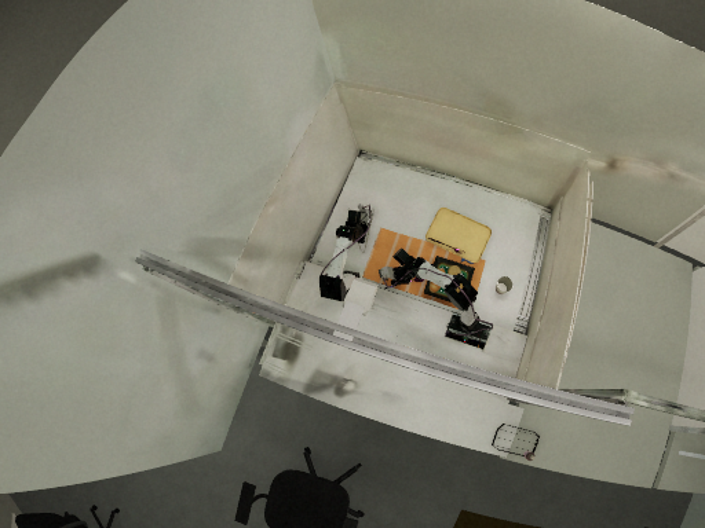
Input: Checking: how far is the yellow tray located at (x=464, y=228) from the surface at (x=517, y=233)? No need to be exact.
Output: 0.3 m.
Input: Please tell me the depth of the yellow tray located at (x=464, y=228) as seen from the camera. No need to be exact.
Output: 1.8 m.
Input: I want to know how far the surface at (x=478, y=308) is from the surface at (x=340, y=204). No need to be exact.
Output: 0.9 m.
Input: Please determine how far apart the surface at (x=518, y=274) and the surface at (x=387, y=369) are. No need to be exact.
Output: 0.8 m.
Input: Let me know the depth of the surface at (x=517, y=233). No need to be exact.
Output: 1.7 m.
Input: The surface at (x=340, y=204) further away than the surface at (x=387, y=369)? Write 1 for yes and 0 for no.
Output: 1
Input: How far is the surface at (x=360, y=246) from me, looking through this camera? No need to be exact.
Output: 1.9 m.
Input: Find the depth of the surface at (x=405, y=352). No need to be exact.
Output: 0.7 m.
